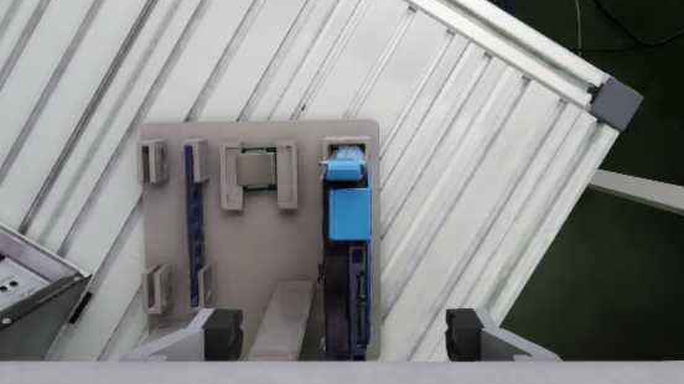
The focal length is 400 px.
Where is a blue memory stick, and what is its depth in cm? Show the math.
Pixel: (192, 233)
Opposite edges: (192, 146), (197, 300)
Size in the image = √((197 - 192)² + (300 - 146)²) = 154 px
True size ≈ 13.1 cm
Distance = focal length · true size / size in the image = 400 · 13.1 / 154 = 34.0 cm
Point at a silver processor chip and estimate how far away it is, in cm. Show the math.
Pixel: (259, 169)
Opposite edges: (255, 147), (257, 190)
Size in the image = √((257 - 255)² + (190 - 147)²) = 43 px
True size ≈ 3.7 cm
Distance = focal length · true size / size in the image = 400 · 3.7 / 43 = 34.4 cm
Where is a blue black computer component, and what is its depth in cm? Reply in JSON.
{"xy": [352, 207], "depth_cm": 20.4}
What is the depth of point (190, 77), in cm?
35.5
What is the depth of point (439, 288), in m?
0.368
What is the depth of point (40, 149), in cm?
35.7
